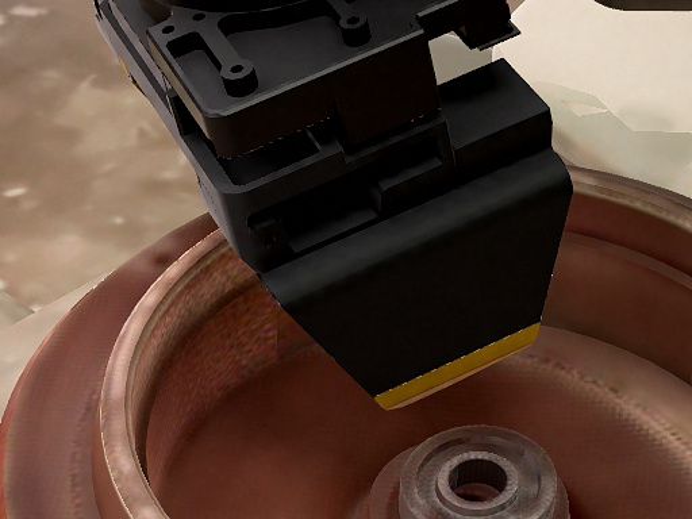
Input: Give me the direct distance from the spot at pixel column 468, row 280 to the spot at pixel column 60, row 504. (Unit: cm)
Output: 8.6 centimeters
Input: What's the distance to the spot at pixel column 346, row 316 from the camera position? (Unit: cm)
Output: 43.5 centimeters
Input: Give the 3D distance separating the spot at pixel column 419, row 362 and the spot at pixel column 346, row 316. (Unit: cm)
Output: 2.2 centimeters
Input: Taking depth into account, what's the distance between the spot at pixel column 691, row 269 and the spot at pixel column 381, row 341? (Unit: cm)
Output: 7.3 centimeters
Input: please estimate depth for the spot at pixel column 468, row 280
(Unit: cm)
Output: 44.2 centimeters
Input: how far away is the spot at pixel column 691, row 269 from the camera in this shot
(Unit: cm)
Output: 47.6 centimeters
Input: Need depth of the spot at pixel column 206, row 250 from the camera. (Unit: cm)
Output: 46.6 centimeters
